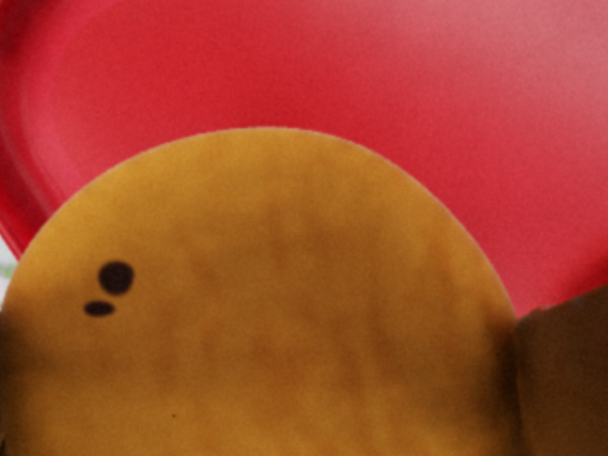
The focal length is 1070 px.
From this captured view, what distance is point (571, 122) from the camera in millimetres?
141

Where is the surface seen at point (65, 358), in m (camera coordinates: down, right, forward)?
(0.010, -0.018, 0.079)

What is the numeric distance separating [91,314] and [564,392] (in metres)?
0.034

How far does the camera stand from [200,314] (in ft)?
0.254

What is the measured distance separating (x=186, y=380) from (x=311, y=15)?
0.070 meters

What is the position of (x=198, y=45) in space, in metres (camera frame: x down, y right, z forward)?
(-0.024, -0.014, 0.137)

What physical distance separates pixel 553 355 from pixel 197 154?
2.9cm

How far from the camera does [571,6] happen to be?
137mm

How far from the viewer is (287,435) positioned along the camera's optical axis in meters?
0.079

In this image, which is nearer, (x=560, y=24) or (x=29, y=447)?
(x=29, y=447)

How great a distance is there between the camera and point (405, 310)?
0.078m

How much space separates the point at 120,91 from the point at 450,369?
0.242 ft

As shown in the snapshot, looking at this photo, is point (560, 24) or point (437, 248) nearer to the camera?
point (437, 248)

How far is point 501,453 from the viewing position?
8.3 centimetres

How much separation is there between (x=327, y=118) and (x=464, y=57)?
0.019 m

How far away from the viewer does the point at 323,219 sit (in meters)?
0.077

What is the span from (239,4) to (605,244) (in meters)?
0.059

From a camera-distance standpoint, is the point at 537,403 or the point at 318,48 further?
the point at 318,48

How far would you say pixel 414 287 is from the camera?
78 millimetres

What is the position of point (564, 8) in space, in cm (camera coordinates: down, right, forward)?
(-2.8, 3.3, 13.7)

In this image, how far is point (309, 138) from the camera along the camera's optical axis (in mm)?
80
